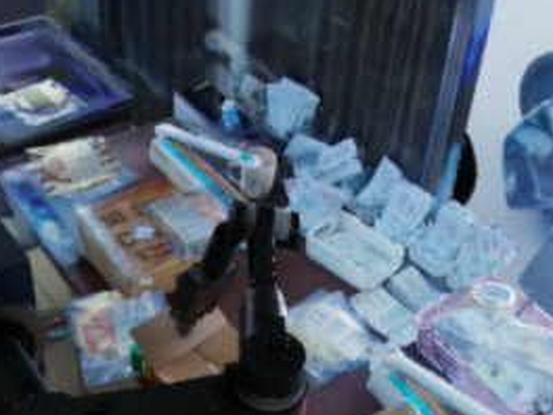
[request] Estimate the true distance between the pale packet located at 438,246 and the spot at pixel 319,36. Use feet. A rough figure will do. Say it as you would aloud.
[reply] two feet
[request] what is distance of the pale packet located at 438,246 to the camera
Use feet. A rough figure will do. Say it as you would aloud.
[reply] seven feet
[request] Verify: the spot at pixel 258,225 has smaller depth from the camera than the spot at pixel 390,68.
[reply] yes
[request] How far does the spot at pixel 319,36 lie from the point of view of this shot? Use feet. A rough figure will do. Say it as you would aloud.
[reply] eight feet
[request] How far would I have to move to get from the spot at pixel 451,84 to the spot at pixel 258,225 in a straight line? Use feet. A rough figure will do. Say it as you would aloud.
[reply] three feet
[request] Estimate the camera's range to the spot at pixel 179,208. Use feet. A rough figure will do. Say it as you would aloud.
[reply] seven feet
[request] What's the distance from my viewpoint to the spot at pixel 451,84? Use feet. A rough figure will do. Say it as you would aloud.
[reply] seven feet
